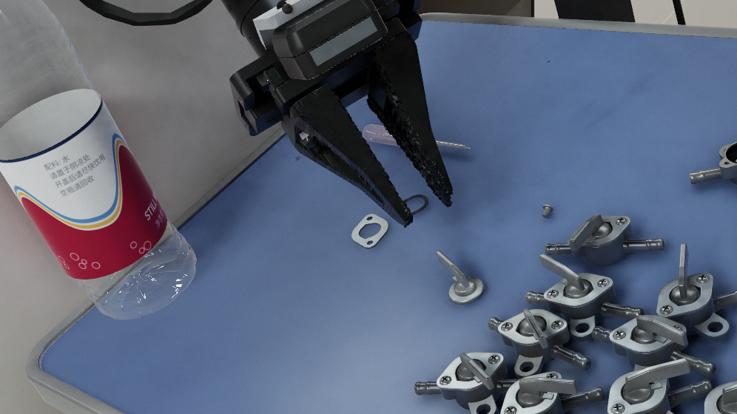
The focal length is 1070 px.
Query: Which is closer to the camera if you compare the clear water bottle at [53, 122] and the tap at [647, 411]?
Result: The tap.
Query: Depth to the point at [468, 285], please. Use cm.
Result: Around 51.4 cm.
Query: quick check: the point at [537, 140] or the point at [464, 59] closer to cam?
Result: The point at [537, 140].
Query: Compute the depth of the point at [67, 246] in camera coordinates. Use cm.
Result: Around 56.5 cm.
